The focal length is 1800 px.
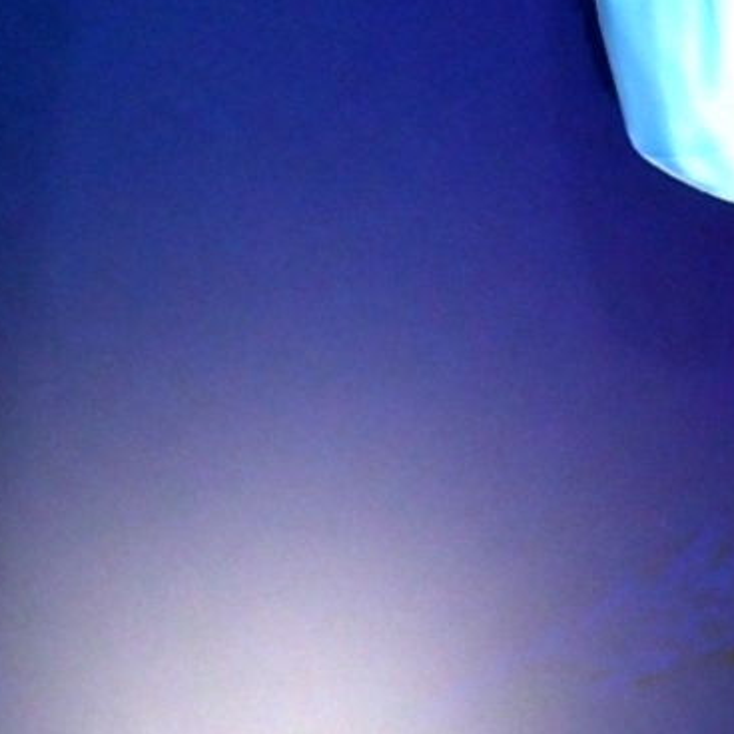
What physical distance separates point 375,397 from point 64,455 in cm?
8.3

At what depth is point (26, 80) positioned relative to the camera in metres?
0.440

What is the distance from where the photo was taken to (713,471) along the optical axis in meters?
0.519

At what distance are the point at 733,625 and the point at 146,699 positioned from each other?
0.572ft

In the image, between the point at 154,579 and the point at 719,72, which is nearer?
the point at 719,72

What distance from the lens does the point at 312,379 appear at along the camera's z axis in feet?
1.573

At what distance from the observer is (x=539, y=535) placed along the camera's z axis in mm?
510

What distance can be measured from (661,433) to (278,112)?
0.477 feet

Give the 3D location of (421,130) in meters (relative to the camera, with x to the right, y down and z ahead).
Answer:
(0.014, -0.062, 0.468)

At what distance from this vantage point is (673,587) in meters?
0.526

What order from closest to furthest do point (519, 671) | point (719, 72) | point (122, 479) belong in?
point (719, 72) < point (122, 479) < point (519, 671)

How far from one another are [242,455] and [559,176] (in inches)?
4.44

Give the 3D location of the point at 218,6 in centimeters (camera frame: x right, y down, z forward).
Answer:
(-3.7, -8.9, 44.6)

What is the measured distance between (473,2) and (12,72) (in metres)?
0.118

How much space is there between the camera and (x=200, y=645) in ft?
1.615

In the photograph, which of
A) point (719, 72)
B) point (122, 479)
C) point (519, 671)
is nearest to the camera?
point (719, 72)

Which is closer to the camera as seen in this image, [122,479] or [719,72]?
[719,72]

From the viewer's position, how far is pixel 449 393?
1.610 feet

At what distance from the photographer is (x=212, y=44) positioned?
449mm

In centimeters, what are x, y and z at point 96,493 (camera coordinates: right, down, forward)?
(-7.0, 3.3, 47.3)

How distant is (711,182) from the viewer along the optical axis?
0.453 metres
